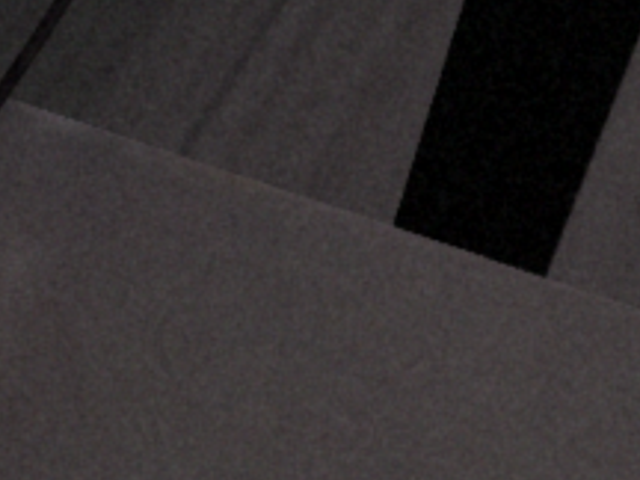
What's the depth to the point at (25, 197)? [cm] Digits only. 38
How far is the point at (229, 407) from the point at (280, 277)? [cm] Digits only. 3
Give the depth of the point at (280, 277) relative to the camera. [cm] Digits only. 38
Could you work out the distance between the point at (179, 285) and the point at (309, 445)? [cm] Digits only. 4
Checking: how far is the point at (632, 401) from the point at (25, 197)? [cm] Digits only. 11
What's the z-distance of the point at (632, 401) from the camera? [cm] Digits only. 38
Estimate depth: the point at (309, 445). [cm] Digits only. 36
